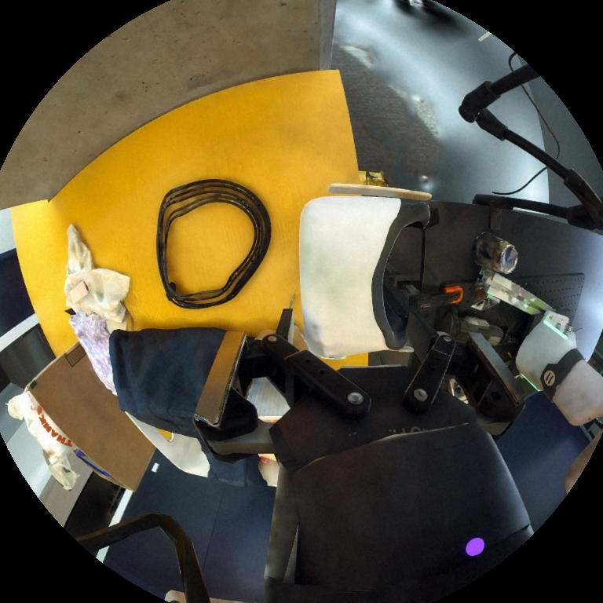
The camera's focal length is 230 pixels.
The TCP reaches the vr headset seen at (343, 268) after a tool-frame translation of 4 mm to the left, 26 mm up and 31 mm forward.
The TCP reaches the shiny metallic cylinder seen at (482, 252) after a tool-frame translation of 258 mm to the right, 35 mm up and 162 mm forward.
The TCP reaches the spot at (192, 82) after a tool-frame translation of 205 mm to the left, 290 mm up and 140 mm forward.
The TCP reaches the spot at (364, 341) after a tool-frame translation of 24 mm to the right, 48 mm down and 32 mm forward.
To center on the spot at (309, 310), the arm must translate left.
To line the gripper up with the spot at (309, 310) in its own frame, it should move 32 mm to the left and 15 mm down.
